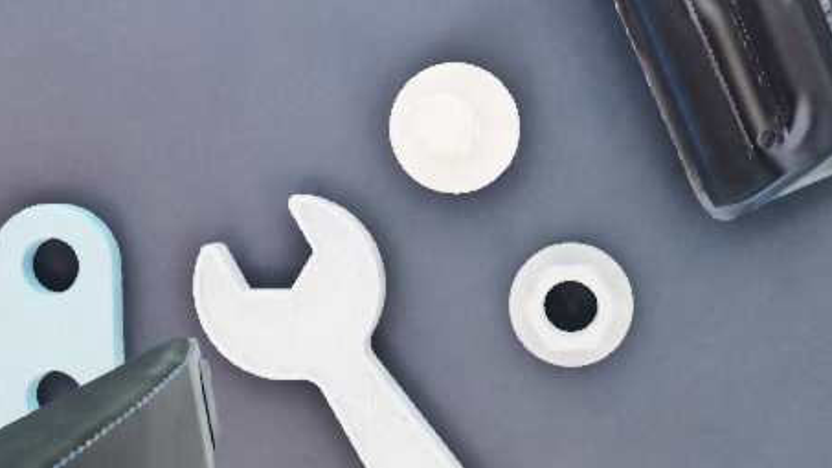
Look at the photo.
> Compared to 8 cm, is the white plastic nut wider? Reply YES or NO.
NO
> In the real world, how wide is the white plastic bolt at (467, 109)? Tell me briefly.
Approximately 3.3 cm.
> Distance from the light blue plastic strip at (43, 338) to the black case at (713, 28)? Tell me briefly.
~19.3 cm
